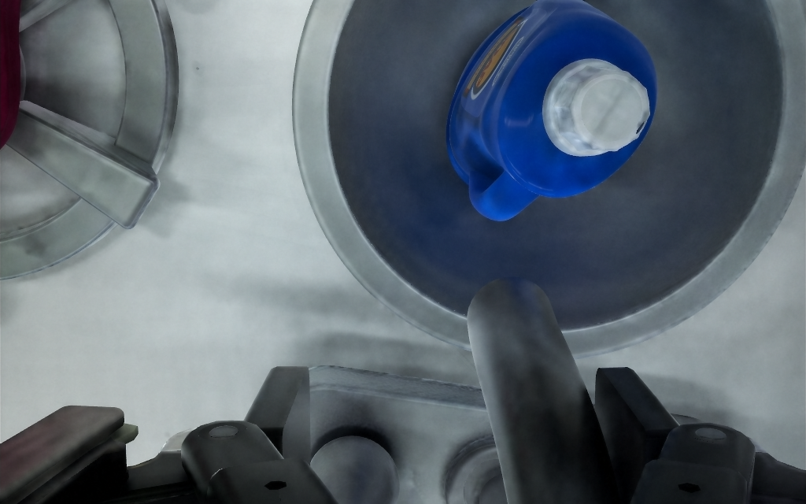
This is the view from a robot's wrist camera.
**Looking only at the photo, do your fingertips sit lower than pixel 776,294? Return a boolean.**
true

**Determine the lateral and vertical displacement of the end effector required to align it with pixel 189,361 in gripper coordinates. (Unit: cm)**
8.0 centimeters left / 2.7 centimeters down

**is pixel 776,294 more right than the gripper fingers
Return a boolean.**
true

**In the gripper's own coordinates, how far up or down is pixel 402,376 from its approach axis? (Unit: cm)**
3.3 centimeters down

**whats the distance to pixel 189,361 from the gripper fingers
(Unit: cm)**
14.8 centimeters

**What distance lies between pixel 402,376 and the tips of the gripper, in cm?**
12.7 centimeters

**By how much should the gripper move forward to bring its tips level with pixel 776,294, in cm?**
12.4 centimeters

